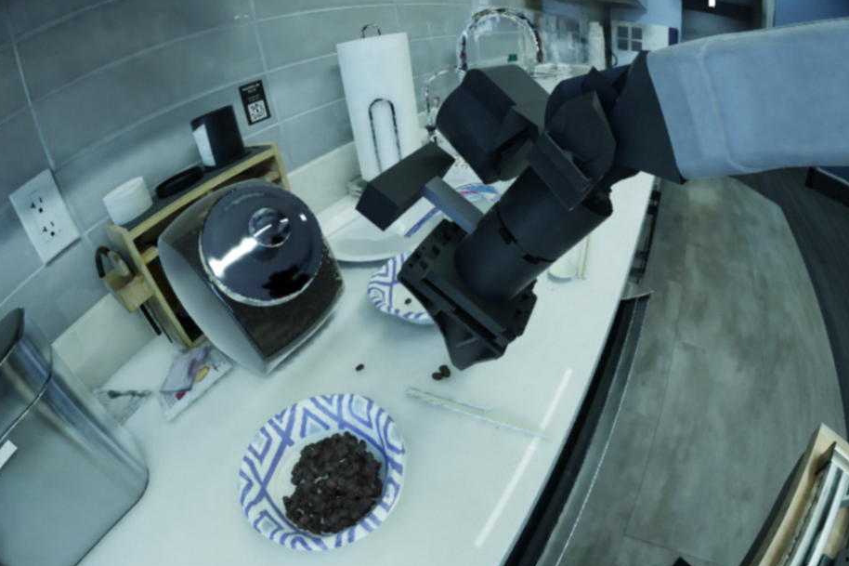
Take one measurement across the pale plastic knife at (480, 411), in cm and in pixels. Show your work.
Actual size ≈ 14.3 cm
Endpoints: (405, 390), (546, 430)
Apparent size = √((546 - 405)² + (430 - 390)²) = 147 px
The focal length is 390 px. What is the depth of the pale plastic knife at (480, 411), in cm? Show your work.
Depth = focal length · actual size / apparent size = 390 · 14.3 / 147 = 37.9 cm
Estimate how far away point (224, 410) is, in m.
0.394
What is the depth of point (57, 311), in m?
0.371
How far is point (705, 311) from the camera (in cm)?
160.7
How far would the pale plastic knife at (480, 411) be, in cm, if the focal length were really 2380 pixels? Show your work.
Depth = focal length · actual size / apparent size = 2380 · 14.3 / 147 = 231.5 cm
